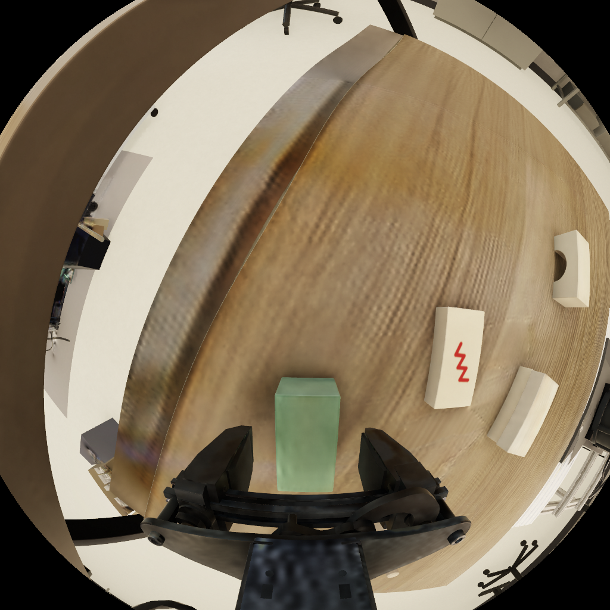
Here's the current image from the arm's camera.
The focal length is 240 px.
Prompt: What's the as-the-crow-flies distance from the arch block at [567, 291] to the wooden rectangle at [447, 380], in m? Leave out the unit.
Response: 0.147

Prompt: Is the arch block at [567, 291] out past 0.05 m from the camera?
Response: yes

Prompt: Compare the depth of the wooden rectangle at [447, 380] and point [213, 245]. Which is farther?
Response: point [213, 245]

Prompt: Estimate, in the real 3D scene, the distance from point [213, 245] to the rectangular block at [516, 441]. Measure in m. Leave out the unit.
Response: 0.244

